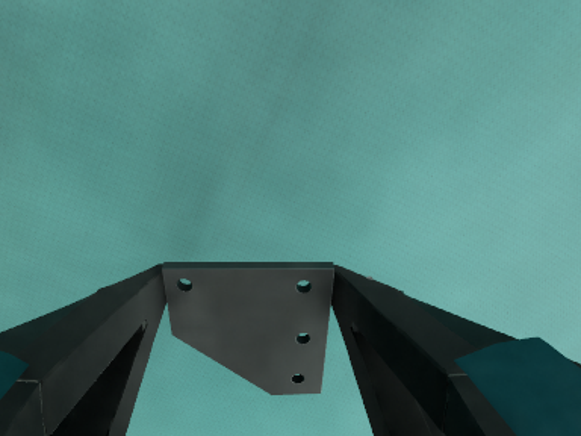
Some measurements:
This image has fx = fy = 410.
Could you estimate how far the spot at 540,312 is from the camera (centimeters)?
approximately 23.2 centimeters
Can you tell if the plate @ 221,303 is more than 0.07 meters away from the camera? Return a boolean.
true
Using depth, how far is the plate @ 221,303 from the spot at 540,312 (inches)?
approximately 7.3 inches
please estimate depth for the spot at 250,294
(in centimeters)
approximately 13.1 centimeters
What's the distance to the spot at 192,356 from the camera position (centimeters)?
approximately 22.9 centimeters
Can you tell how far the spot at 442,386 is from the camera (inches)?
approximately 2.8 inches
